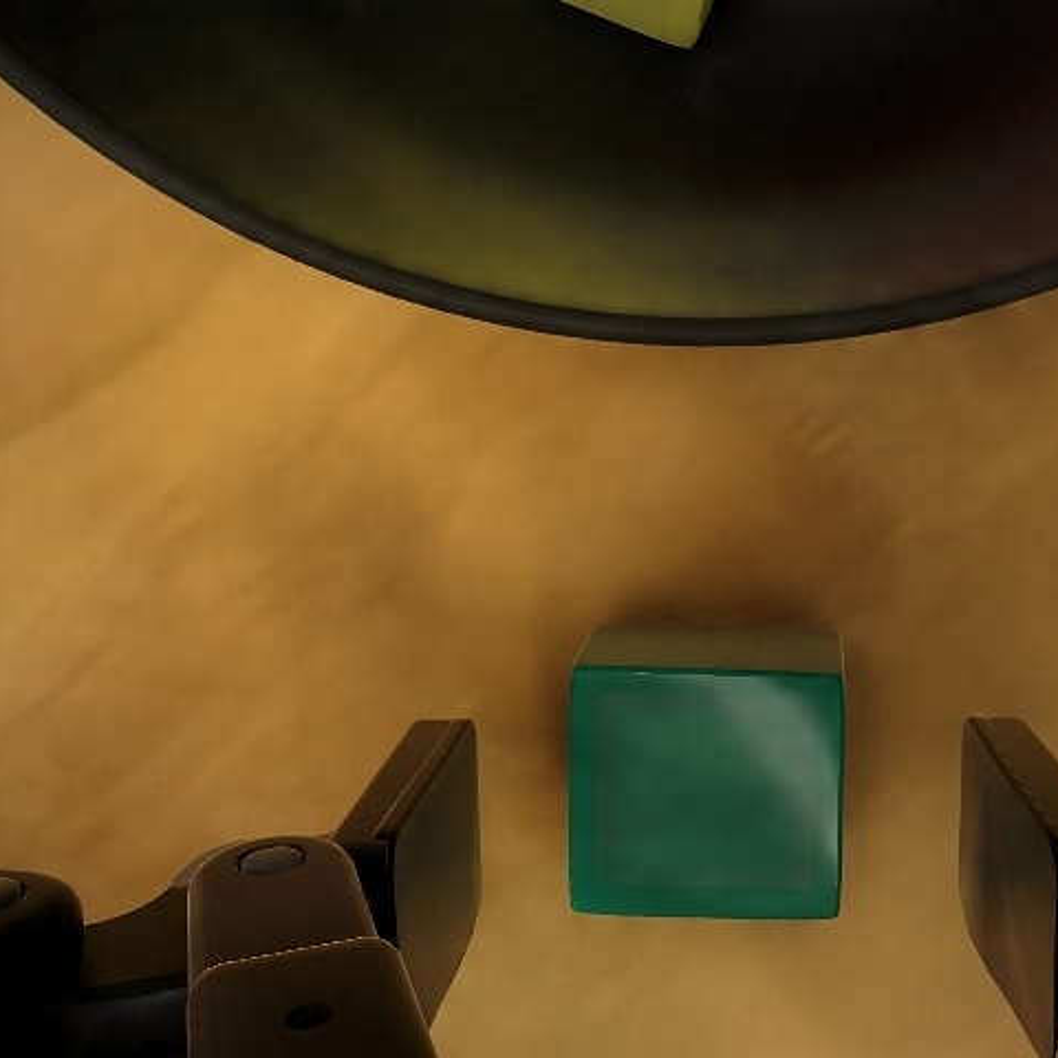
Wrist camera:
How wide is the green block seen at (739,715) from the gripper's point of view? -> 3.4 cm
